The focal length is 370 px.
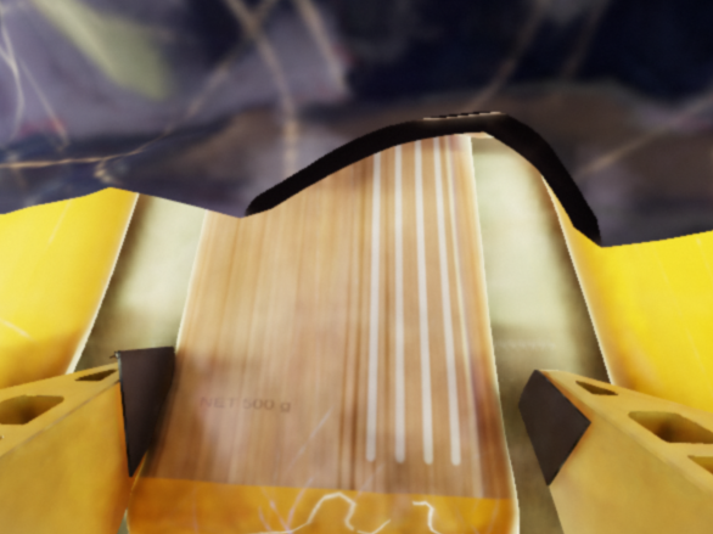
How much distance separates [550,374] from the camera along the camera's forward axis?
84mm

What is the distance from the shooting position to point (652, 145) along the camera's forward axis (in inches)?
0.65

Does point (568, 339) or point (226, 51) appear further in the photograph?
point (568, 339)

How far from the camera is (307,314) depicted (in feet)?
0.285

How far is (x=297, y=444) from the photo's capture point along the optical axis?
75mm

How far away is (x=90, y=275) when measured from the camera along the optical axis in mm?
97

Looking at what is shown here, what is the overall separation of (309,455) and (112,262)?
7.8 cm

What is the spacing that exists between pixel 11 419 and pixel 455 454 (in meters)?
0.086

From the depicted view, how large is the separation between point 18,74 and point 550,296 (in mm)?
124

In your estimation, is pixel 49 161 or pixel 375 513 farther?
pixel 375 513

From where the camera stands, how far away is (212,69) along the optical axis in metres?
0.020

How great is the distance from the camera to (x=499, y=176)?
0.437ft

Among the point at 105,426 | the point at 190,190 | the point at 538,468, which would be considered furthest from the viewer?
the point at 538,468

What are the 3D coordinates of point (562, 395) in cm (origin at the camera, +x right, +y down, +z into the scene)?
(4.3, 2.7, 7.8)

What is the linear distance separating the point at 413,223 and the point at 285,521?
0.241 ft

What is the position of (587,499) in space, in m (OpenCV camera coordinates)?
(0.044, 0.045, 0.070)

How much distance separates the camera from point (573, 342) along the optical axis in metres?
0.110
